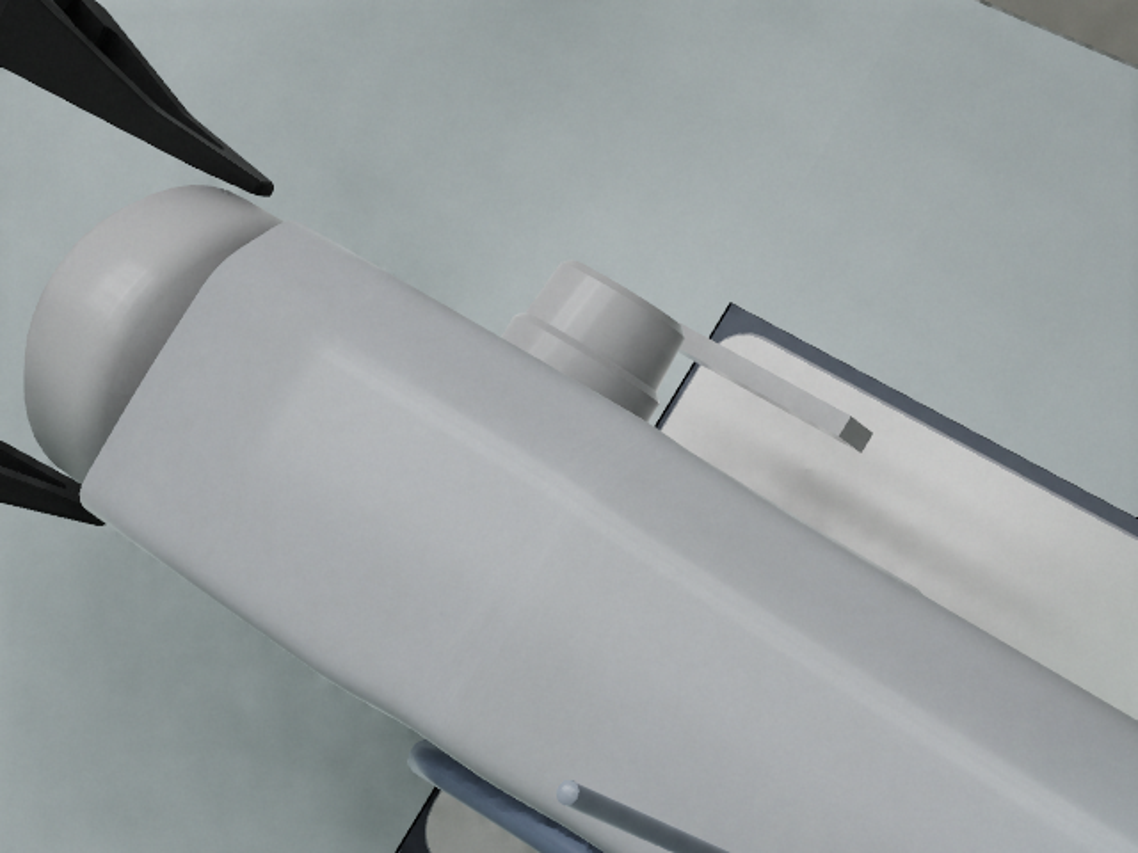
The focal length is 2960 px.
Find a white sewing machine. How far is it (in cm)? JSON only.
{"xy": [500, 516], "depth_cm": 61.4}
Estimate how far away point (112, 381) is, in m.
0.700
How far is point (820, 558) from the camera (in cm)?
58.5
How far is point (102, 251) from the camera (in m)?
0.707
